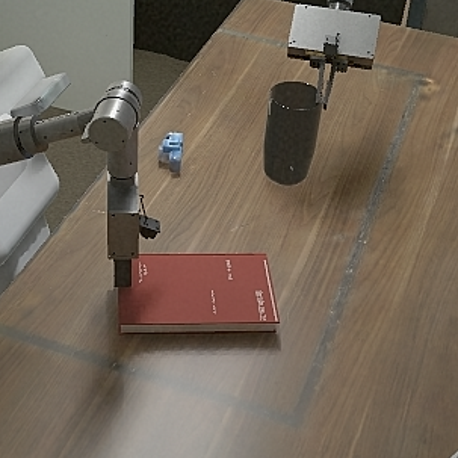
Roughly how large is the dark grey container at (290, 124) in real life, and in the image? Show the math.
Real size ≈ 18.5 cm
Edges: (285, 185), (298, 81)
Size in the image = √((298 - 285)² + (185 - 81)²) = 105 px
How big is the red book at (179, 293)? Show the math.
Real size ≈ 23.5 cm
Edges: (118, 294), (273, 292)
Size in the image = √((273 - 118)² + (294 - 292)²) = 155 px
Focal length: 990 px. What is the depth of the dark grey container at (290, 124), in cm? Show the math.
Distance = focal length × real size / size in the image = 990 × 18.5 / 105 = 174.4 cm
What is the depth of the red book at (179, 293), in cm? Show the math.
Distance = focal length × real size / size in the image = 990 × 23.5 / 155 = 150.1 cm
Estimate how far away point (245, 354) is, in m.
1.452
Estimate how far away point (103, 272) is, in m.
1.582
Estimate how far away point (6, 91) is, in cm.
204.9
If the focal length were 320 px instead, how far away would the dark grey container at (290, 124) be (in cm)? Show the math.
Distance = focal length × real size / size in the image = 320 × 18.5 / 105 = 56.4 cm
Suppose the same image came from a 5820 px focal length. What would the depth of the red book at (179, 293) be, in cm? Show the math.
Distance = focal length × real size / size in the image = 5820 × 23.5 / 155 = 882.4 cm
